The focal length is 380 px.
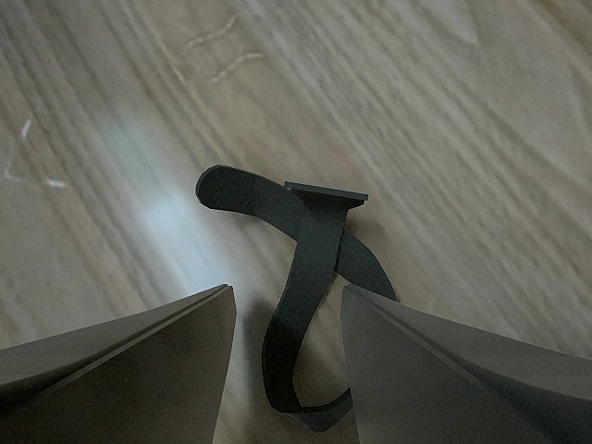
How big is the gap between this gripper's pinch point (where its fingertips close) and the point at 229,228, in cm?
3.1

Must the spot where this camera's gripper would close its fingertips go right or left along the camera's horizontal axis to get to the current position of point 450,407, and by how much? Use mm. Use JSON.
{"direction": "right", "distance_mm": 16}

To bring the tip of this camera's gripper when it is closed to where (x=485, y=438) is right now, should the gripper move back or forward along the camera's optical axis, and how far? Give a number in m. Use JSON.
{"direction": "back", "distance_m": 0.070}

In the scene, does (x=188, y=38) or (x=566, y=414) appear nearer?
(x=566, y=414)

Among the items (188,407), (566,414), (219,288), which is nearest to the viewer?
(566,414)

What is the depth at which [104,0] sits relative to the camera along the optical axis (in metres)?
0.13

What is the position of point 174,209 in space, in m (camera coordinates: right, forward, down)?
(-0.038, 0.118, -0.004)

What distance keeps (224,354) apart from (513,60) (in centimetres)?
13.0

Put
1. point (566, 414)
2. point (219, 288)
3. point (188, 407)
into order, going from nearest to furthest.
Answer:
1. point (566, 414)
2. point (188, 407)
3. point (219, 288)

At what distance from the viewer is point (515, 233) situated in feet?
0.38

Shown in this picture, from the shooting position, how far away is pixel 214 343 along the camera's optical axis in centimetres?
7.6

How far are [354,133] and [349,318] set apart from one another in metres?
0.06

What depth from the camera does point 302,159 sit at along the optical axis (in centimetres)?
12.1

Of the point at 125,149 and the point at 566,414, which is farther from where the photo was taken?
the point at 125,149

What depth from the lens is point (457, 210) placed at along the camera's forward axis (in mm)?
116

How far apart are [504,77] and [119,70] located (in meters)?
0.13

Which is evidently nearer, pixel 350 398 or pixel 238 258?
pixel 350 398

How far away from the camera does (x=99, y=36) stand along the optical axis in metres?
0.13

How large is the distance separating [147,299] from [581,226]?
0.438 feet

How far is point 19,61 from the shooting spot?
0.13 m

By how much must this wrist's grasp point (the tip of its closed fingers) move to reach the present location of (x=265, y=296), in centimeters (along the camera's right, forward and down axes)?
(-0.7, 1.4, 0.2)

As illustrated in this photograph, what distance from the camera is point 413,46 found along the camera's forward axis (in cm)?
12.8

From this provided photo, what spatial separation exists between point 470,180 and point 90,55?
0.439 ft

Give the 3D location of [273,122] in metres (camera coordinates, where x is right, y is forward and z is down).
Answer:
(-0.007, 0.123, -0.033)

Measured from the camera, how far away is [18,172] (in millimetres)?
121

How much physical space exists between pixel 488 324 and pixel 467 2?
109 mm

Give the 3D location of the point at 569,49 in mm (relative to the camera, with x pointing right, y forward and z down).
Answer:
(92, 127, -58)
